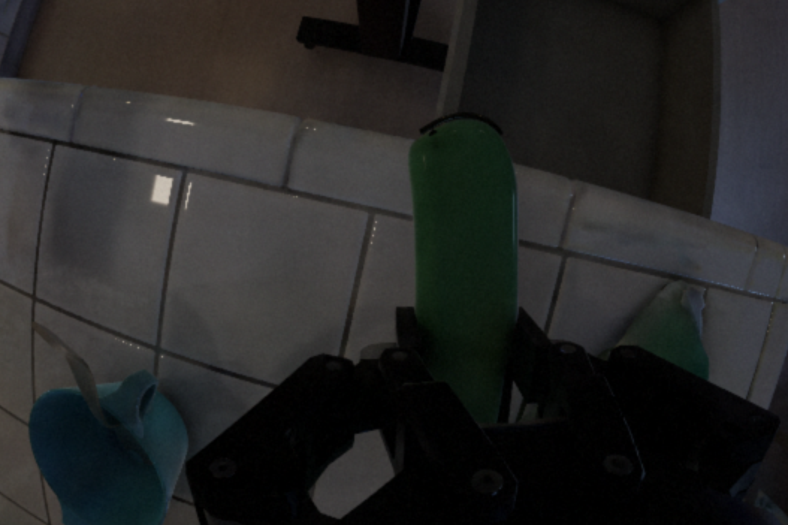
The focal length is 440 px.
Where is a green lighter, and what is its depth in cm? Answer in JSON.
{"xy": [444, 183], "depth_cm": 14.2}
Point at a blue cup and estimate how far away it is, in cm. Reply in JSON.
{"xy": [123, 492], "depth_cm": 21.1}
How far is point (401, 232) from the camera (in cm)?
23.5
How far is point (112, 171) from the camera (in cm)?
24.1
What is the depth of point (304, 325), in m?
0.237
